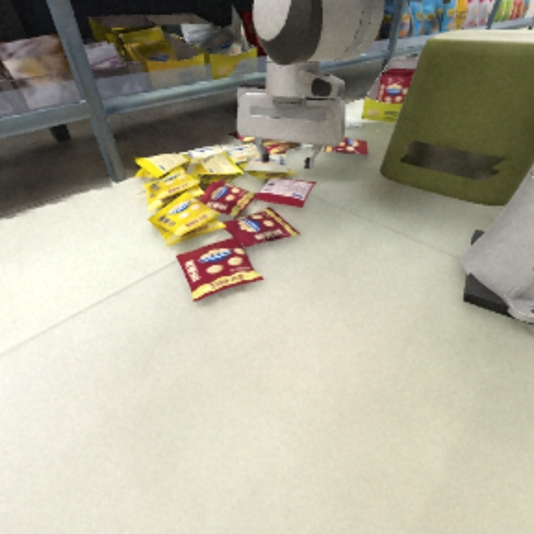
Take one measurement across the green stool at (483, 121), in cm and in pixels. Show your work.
Actual span ≈ 35.1 cm
Edges: (456, 197), (517, 29)
Span in pixels = sqrt((517 - 456)^2 + (197 - 29)^2) = 179 px
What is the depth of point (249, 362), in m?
0.33
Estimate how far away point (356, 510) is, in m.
0.23
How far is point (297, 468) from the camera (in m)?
0.26
